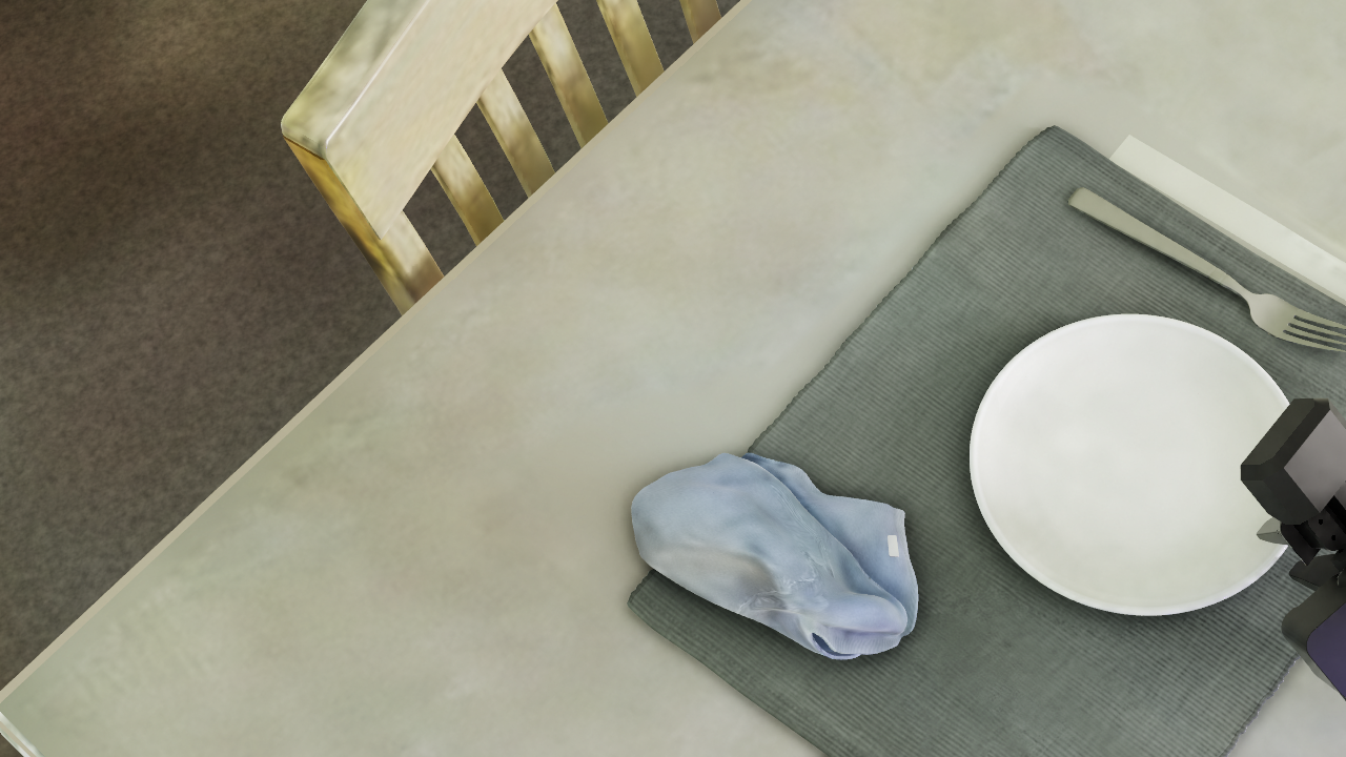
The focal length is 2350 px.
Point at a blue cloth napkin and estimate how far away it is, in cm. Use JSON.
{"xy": [839, 550], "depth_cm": 137.2}
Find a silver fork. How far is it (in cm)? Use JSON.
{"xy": [1107, 213], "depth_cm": 148.6}
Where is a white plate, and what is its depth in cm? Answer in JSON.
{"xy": [1078, 427], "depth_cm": 141.5}
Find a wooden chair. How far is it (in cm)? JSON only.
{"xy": [429, 57], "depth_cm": 146.7}
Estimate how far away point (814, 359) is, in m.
1.461
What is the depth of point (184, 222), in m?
2.439
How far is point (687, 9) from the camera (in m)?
1.680
